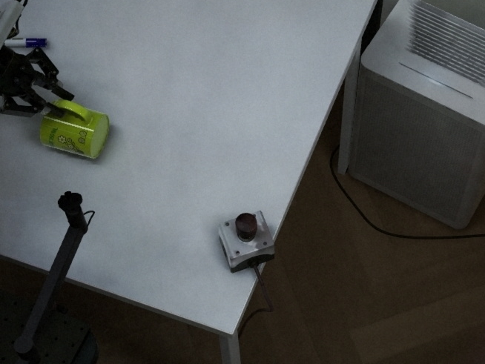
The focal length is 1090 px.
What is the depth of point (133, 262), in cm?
189.5
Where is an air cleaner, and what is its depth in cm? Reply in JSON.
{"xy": [429, 147], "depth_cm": 253.5}
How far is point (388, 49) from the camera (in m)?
2.443
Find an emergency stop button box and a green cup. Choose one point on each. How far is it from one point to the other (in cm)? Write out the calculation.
Emergency stop button box: at (255, 241), depth ≈ 187.0 cm
Green cup: at (63, 133), depth ≈ 193.1 cm
Gap in the image plane ≈ 39.4 cm
Depth gap = 193.1 - 187.0 = 6.1 cm
Straight-line distance = √(gap in the image plane² + depth gap²) = √(39.4² + 6.1²) = 39.9 cm
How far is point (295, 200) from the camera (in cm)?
279.7
